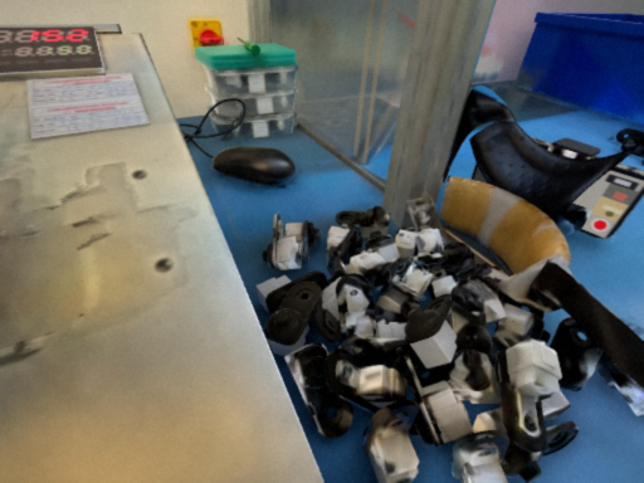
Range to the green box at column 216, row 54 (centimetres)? 45.6cm
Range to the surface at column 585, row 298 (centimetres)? 20.5cm
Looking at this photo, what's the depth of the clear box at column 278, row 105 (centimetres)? 53.4cm
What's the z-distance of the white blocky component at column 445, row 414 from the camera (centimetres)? 18.1cm
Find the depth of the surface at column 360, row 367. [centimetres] 20.1cm
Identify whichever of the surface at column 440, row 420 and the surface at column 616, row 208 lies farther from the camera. the surface at column 616, row 208
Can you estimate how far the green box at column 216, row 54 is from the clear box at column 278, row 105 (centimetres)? 11.4cm
